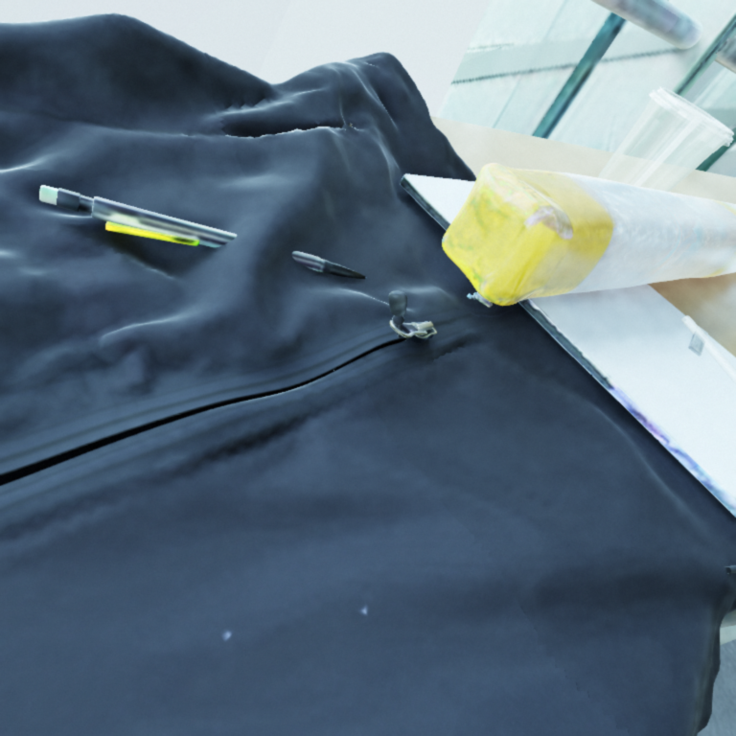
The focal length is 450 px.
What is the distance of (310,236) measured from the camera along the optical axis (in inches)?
9.24

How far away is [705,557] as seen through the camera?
7.66 inches

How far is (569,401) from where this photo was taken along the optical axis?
0.238 meters

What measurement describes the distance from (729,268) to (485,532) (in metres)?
0.490

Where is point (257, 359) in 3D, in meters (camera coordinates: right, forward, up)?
(-0.044, 0.178, 0.003)

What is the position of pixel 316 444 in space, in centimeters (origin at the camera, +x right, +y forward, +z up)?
(-1.9, 16.7, -2.8)

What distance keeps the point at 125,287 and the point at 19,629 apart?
0.370 feet

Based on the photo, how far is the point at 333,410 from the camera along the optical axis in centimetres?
18.1

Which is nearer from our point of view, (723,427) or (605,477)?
(605,477)

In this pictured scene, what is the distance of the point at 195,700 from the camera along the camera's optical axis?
109mm

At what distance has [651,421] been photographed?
24.0 cm

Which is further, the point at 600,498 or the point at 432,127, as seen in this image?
the point at 432,127

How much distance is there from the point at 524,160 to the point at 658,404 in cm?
38.9

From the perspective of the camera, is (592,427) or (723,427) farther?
(723,427)

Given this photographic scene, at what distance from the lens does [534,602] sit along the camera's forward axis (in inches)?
5.81

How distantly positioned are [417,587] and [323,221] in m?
0.187

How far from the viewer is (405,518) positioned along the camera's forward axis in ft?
0.526
